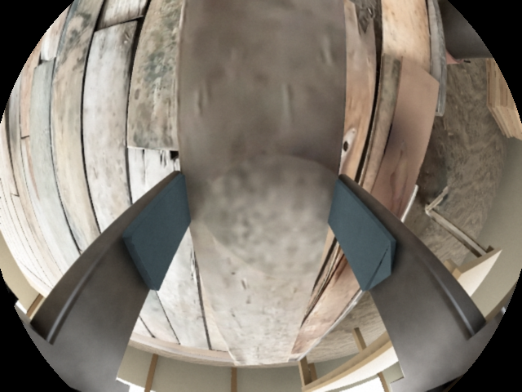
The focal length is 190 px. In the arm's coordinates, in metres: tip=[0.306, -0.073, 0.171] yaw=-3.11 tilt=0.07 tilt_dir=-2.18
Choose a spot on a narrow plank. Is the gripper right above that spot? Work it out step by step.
Narrow plank: at (393, 80)
Spot straight below the gripper: (254, 154)
Gap right in the image ~ 0.140 m
Gap up in the image ~ 0.092 m
Image right, in the arm's axes = (cos(yaw), sin(yaw)) = (cos(-3.11), sin(-3.11)) = (-1.000, -0.032)
Image up, in the arm's axes = (-sin(yaw), cos(yaw)) = (0.032, -1.000)
Move = gap right * image right + gap up * image up = 0.140 * (-1.000, -0.032) + 0.092 * (0.032, -1.000) = (-0.137, -0.096) m
New position = tip + move = (0.306, -0.073) + (-0.137, -0.096) = (0.169, -0.169) m
Distance to move = sqrt((-0.137)**2 + (-0.096)**2) = 0.167 m
Lined up (within 0.02 m)? 0.167 >= 0.02, so no
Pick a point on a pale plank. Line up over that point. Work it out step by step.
Pale plank: at (59, 236)
Spot straight below the gripper: (254, 154)
Gap right in the image ~ -0.360 m
Gap up in the image ~ -0.124 m
Image right, in the arm's axes = (cos(yaw), sin(yaw)) = (cos(-3.11), sin(-3.11)) = (-1.000, -0.032)
Image up, in the arm's axes = (-sin(yaw), cos(yaw)) = (0.032, -1.000)
Move = gap right * image right + gap up * image up = -0.360 * (-1.000, -0.032) + (-0.124) * (0.032, -1.000) = (0.356, 0.136) m
New position = tip + move = (0.306, -0.073) + (0.356, 0.136) = (0.662, 0.063) m
Distance to move = sqrt(0.356**2 + 0.136**2) = 0.381 m
Lined up before moving (within 0.02 m)? 0.381 >= 0.02, so no
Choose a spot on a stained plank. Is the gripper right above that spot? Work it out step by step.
Stained plank: at (71, 182)
Spot straight below the gripper: (254, 154)
Gap right in the image ~ -0.249 m
Gap up in the image ~ -0.022 m
Image right, in the arm's axes = (cos(yaw), sin(yaw)) = (cos(-3.11), sin(-3.11)) = (-1.000, -0.032)
Image up, in the arm's axes = (-sin(yaw), cos(yaw)) = (0.032, -1.000)
Move = gap right * image right + gap up * image up = -0.249 * (-1.000, -0.032) + (-0.022) * (0.032, -1.000) = (0.248, 0.030) m
New position = tip + move = (0.306, -0.073) + (0.248, 0.030) = (0.554, -0.043) m
Distance to move = sqrt(0.248**2 + 0.030**2) = 0.250 m
Lined up (within 0.02 m)? 0.250 >= 0.02, so no
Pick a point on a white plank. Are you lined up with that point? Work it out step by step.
White plank: at (116, 178)
Spot straight below the gripper: (254, 154)
Gap right in the image ~ -0.158 m
Gap up in the image ~ -0.022 m
Image right, in the arm's axes = (cos(yaw), sin(yaw)) = (cos(-3.11), sin(-3.11)) = (-1.000, -0.032)
Image up, in the arm's axes = (-sin(yaw), cos(yaw)) = (0.032, -1.000)
Move = gap right * image right + gap up * image up = -0.158 * (-1.000, -0.032) + (-0.022) * (0.032, -1.000) = (0.157, 0.027) m
New position = tip + move = (0.306, -0.073) + (0.157, 0.027) = (0.463, -0.046) m
Distance to move = sqrt(0.157**2 + 0.027**2) = 0.159 m
Lined up (within 0.02 m)? 0.159 >= 0.02, so no
